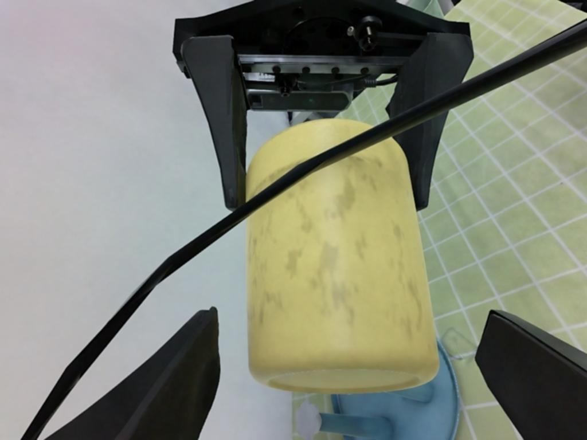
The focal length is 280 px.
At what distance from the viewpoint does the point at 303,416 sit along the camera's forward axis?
11.23 inches

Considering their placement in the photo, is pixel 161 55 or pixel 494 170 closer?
pixel 494 170

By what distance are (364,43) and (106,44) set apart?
0.719 metres

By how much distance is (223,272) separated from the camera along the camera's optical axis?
521mm

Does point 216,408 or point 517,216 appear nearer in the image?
point 517,216

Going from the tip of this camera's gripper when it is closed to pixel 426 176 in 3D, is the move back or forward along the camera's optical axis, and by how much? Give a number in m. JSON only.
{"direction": "forward", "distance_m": 0.028}

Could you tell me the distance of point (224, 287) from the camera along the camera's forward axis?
1.661 feet

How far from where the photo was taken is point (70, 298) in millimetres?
350

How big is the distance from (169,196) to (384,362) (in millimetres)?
528

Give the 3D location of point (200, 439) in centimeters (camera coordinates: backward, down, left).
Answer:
(-36.7, 28.3, 12.0)

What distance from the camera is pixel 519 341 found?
7.8 cm

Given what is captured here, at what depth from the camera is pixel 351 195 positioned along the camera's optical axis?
88mm

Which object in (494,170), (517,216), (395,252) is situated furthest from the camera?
(494,170)

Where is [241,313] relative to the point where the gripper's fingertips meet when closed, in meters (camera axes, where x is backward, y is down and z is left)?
(-0.407, 0.124, 0.110)

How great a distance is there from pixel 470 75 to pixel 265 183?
1.811ft

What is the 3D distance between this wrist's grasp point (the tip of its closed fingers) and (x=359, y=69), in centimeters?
12.8

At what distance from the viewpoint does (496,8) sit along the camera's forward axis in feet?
1.675

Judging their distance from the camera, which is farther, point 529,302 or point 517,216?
point 517,216

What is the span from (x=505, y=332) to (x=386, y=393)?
34.6 cm

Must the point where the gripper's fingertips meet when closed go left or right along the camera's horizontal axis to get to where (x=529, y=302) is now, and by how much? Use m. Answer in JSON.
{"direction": "right", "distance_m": 0.229}

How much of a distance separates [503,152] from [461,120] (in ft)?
0.345

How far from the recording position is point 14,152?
39.0 cm

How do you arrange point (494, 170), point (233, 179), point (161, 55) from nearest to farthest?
point (233, 179)
point (494, 170)
point (161, 55)

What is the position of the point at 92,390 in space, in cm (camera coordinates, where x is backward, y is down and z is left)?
(-32.2, 19.3, 22.7)

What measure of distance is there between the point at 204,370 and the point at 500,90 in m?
0.544

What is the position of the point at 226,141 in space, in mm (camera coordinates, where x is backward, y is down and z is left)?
(-122, -34, 29)

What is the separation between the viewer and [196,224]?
0.534 metres
